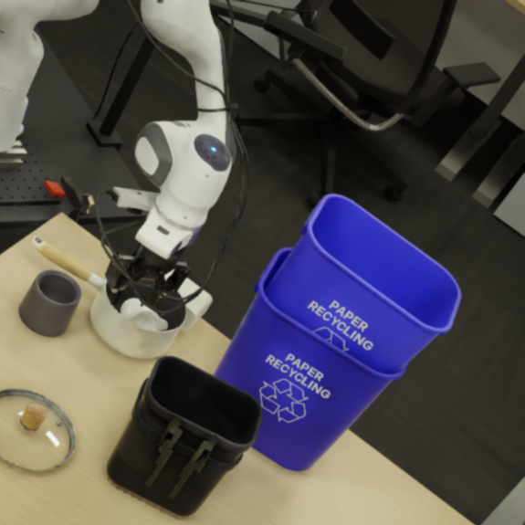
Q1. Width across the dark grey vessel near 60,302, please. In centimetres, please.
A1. 9 cm.

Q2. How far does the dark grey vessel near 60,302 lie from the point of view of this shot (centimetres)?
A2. 244 cm.

